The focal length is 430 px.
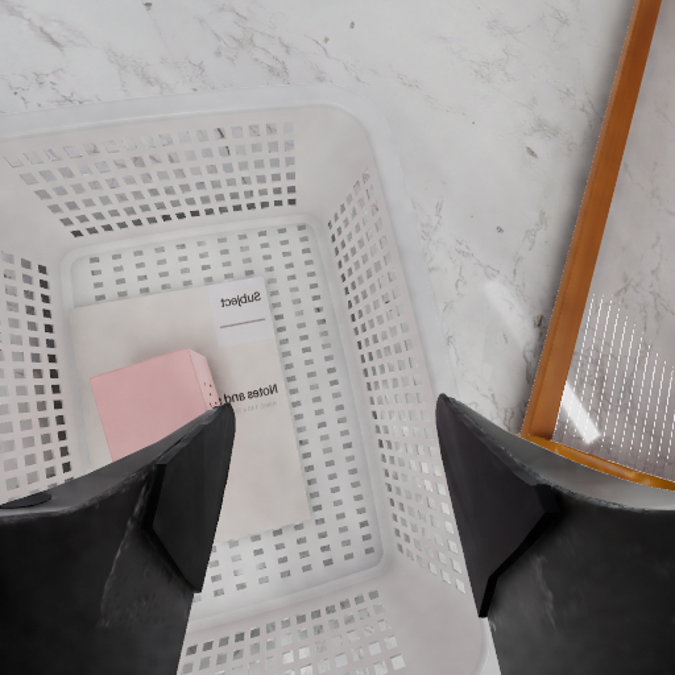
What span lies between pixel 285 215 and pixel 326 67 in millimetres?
142

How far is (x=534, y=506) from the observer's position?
0.07 metres

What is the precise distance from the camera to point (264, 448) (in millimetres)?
313

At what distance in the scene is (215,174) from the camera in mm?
282

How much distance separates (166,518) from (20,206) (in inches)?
10.36

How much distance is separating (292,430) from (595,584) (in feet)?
0.88

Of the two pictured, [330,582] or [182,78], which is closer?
[330,582]

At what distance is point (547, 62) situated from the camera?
397 millimetres

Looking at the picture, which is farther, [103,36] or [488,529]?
[103,36]

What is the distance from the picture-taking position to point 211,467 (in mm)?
124

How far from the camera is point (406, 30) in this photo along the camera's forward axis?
1.257 ft

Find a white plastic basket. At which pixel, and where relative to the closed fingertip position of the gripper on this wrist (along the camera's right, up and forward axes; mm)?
(343, 139), offset (6, 142, 125)

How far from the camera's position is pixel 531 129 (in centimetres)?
38.6

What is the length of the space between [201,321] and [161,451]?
23.2 cm

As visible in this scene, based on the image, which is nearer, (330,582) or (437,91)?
(330,582)

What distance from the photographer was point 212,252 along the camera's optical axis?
1.089 ft

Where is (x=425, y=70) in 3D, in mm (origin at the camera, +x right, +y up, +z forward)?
(78, 236, 380)

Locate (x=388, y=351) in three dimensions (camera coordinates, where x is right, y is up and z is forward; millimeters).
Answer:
(40, -11, 341)
